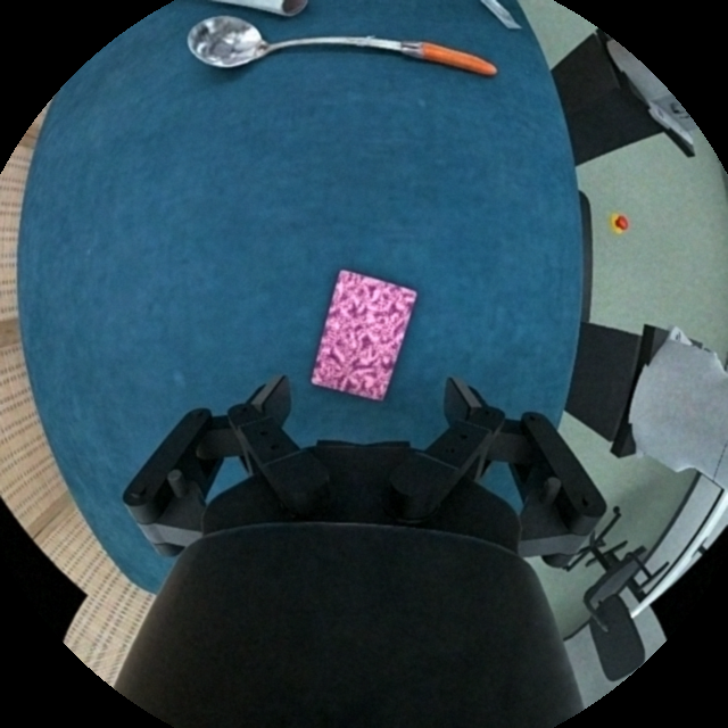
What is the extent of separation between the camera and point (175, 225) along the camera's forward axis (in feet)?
0.59

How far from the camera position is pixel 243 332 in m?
0.21

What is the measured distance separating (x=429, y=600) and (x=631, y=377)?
386 mm

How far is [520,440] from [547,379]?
17.2 cm

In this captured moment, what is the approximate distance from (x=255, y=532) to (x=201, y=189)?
0.813 feet

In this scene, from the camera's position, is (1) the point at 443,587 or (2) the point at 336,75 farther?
(2) the point at 336,75

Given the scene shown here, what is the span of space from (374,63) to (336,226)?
0.562 ft

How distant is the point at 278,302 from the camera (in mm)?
201

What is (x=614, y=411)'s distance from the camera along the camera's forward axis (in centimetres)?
25.6

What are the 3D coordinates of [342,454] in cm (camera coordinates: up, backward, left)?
(-2.8, -8.3, 0.6)

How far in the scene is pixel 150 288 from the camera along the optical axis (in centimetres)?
19.2

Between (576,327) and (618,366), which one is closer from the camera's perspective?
(576,327)

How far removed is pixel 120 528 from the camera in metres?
0.27

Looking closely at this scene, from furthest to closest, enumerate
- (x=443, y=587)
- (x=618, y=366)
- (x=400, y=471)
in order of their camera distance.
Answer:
1. (x=618, y=366)
2. (x=400, y=471)
3. (x=443, y=587)

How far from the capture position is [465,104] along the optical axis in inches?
6.26

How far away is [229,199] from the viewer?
178mm

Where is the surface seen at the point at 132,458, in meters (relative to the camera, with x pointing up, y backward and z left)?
(-0.109, -0.236, 0.267)
